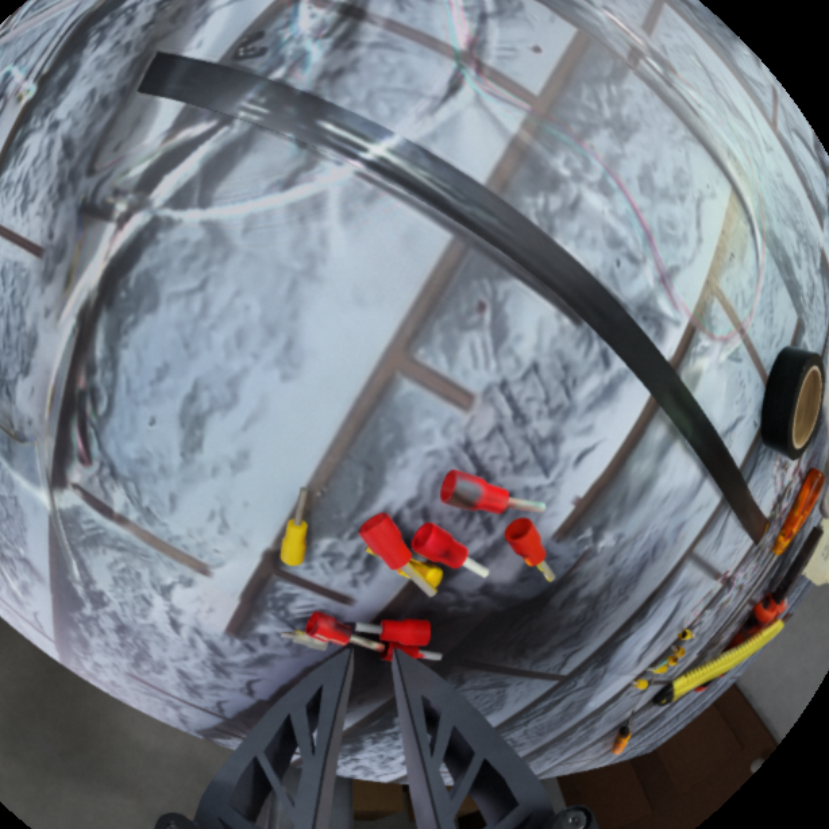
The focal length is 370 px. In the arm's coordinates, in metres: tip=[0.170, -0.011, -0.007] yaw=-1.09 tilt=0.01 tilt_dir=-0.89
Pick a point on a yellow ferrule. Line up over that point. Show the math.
Yellow ferrule: at (296, 538)
Spot straight below the gripper: (368, 596)
Offset right in the picture ≈ -0.023 m
Offset up in the picture ≈ 0.031 m
Picture right, in the arm's axes = (cos(yaw), sin(yaw)) = (cos(-1.09), sin(-1.09)) = (0.462, -0.887)
Picture up, in the arm's axes = (-sin(yaw), cos(yaw)) = (0.887, 0.462)
Move = offset right × picture right + offset up × picture up = -0.023 × (0.462, -0.887) + 0.031 × (0.887, 0.462) = (0.017, 0.035) m
Goal = tip + move = (0.170, -0.011) + (0.017, 0.035) = (0.187, 0.024) m
Distance to move = √(0.017² + 0.035²) = 0.039 m
Lined up already (within 0.02 m)? 0.039 ≥ 0.02, so no
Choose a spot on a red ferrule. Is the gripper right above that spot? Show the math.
Red ferrule: at (462, 492)
Spot straight below the gripper: (368, 596)
Offset right in the picture ≈ 0.026 m
Offset up in the picture ≈ 0.050 m
Picture right, in the arm's axes = (cos(yaw), sin(yaw)) = (cos(-1.09), sin(-1.09)) = (0.462, -0.887)
Picture up, in the arm's axes = (-sin(yaw), cos(yaw)) = (0.887, 0.462)
Move = offset right × picture right + offset up × picture up = 0.026 × (0.462, -0.887) + 0.050 × (0.887, 0.462) = (0.056, 0.000) m
Goal = tip + move = (0.170, -0.011) + (0.056, 0.000) = (0.226, -0.011) m
Distance to move = √(0.056² + 0.000²) = 0.056 m
Lined up (within 0.02 m)? 0.056 ≥ 0.02, so no
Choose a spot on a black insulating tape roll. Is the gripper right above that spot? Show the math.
Black insulating tape roll: at (775, 424)
Spot straight below the gripper: (368, 596)
Offset right in the picture ≈ 0.196 m
Offset up in the picture ≈ 0.067 m
Picture right, in the arm's axes = (cos(yaw), sin(yaw)) = (cos(-1.09), sin(-1.09)) = (0.462, -0.887)
Picture up, in the arm's axes = (-sin(yaw), cos(yaw)) = (0.887, 0.462)
Move = offset right × picture right + offset up × picture up = 0.196 × (0.462, -0.887) + 0.067 × (0.887, 0.462) = (0.150, -0.143) m
Goal = tip + move = (0.170, -0.011) + (0.150, -0.143) = (0.320, -0.154) m
Distance to move = √(0.150² + (-0.143)²) = 0.207 m
Lined up (within 0.02 m)? 0.207 ≥ 0.02, so no
